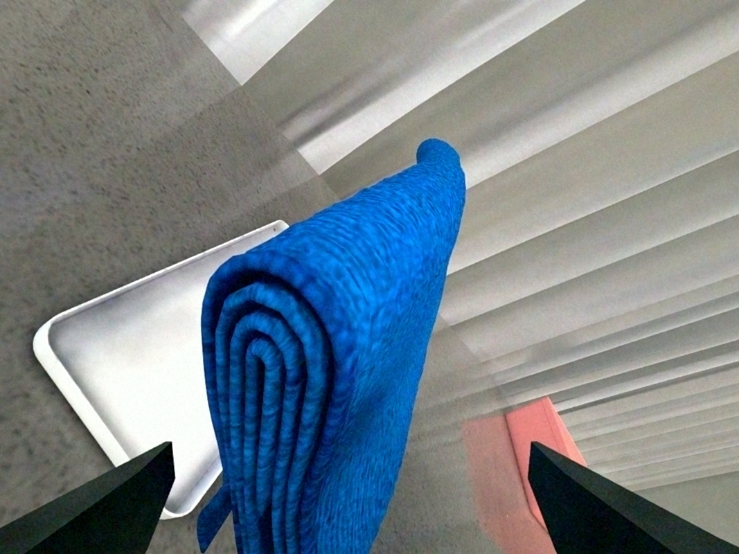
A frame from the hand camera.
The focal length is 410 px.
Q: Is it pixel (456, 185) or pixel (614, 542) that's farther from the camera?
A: Pixel (456, 185).
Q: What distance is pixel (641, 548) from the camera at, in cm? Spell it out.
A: Seven centimetres.
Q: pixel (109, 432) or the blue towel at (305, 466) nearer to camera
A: The blue towel at (305, 466).
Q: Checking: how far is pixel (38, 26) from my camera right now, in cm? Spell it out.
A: Twenty-three centimetres.
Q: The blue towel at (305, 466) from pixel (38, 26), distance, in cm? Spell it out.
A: Thirty centimetres.
